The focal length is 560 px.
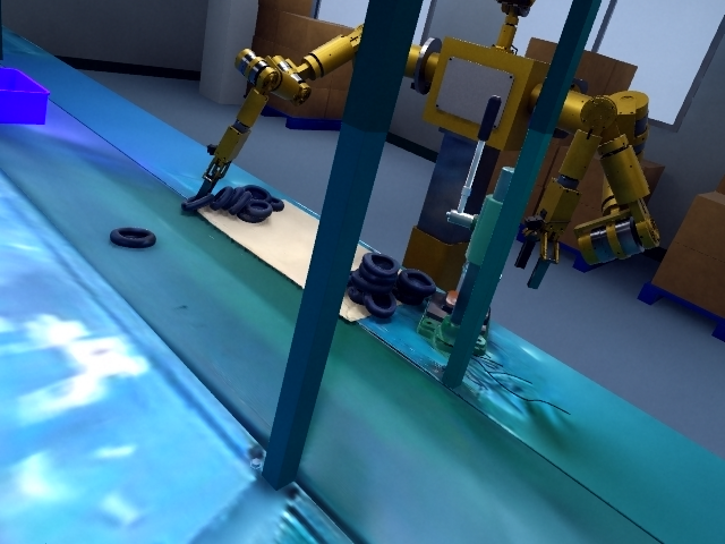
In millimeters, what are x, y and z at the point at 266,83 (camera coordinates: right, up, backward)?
(-247, 486, -1431)

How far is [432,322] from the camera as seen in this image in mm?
1248

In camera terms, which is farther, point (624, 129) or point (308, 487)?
point (624, 129)

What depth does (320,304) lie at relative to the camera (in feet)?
2.09

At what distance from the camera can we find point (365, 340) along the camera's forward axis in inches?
45.86

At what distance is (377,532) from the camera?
2.436 feet

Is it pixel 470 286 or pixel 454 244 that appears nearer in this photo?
pixel 470 286

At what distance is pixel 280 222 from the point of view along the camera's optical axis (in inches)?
63.74

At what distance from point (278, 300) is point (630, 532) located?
781 millimetres

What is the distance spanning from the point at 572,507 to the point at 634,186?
2.073 ft

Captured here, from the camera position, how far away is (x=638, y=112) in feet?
4.21

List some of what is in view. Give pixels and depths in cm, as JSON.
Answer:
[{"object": "dark blue ear cushion", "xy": [253, 205], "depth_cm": 161.4}]

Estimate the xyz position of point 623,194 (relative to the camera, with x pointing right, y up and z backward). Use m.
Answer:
(0.531, 0.158, -1.129)

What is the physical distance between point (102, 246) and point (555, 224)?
99.6 centimetres

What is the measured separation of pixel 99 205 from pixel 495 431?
3.700 ft

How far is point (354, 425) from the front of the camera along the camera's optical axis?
92.0cm

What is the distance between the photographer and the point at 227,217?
1.56 m

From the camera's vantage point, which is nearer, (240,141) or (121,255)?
(121,255)
